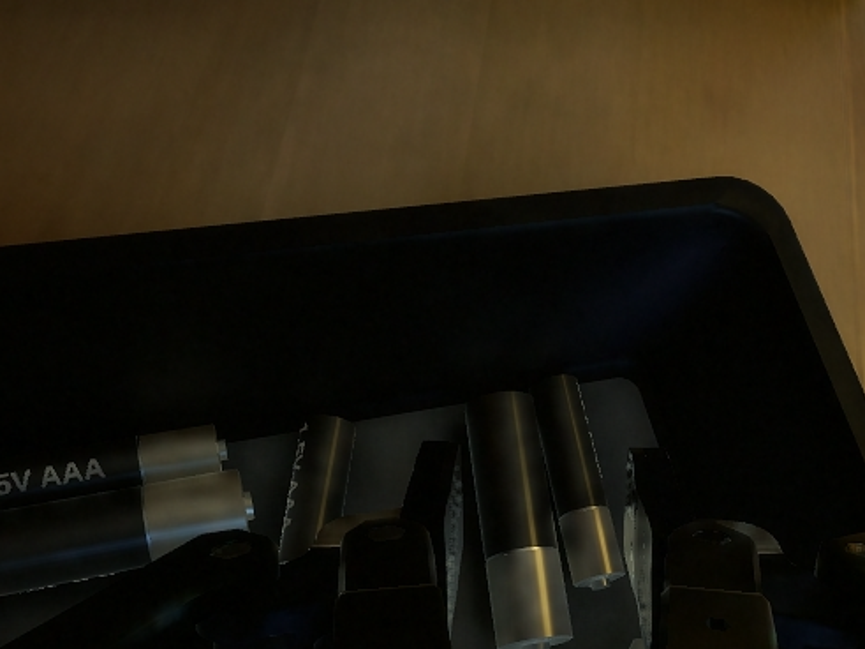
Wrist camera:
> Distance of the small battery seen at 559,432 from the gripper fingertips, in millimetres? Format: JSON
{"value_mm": 20}
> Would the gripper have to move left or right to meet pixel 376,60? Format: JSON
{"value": "left"}
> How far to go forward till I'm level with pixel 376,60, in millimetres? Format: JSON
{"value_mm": 84}
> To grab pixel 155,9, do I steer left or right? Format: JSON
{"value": "left"}
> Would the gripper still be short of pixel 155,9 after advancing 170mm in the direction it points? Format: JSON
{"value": false}
